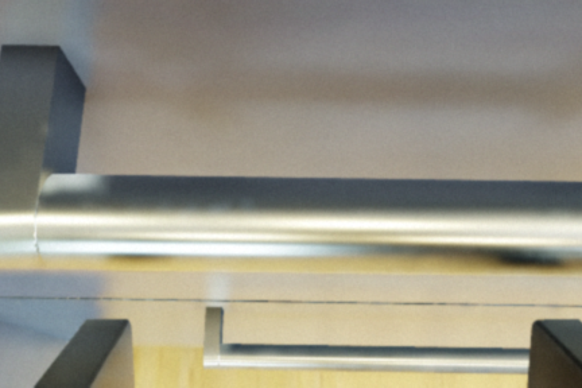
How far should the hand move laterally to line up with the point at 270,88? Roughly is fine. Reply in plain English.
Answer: Approximately 1 centimeter left.
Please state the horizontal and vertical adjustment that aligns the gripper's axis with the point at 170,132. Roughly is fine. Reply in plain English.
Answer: The gripper should go 3 centimeters left and 4 centimeters up.
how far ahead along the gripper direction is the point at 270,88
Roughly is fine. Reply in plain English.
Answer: Estimated 2 centimeters.
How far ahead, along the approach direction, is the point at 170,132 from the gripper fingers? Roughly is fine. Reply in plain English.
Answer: 4 centimeters from the fingertips.
